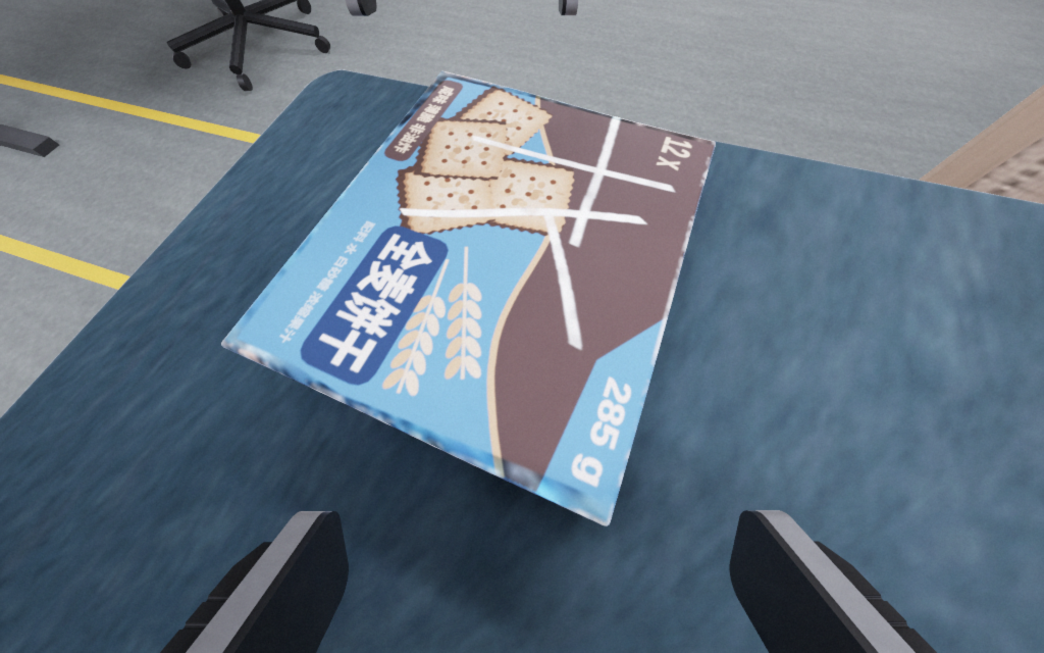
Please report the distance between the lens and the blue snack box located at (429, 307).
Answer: 13 cm
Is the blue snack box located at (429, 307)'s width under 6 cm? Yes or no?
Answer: no
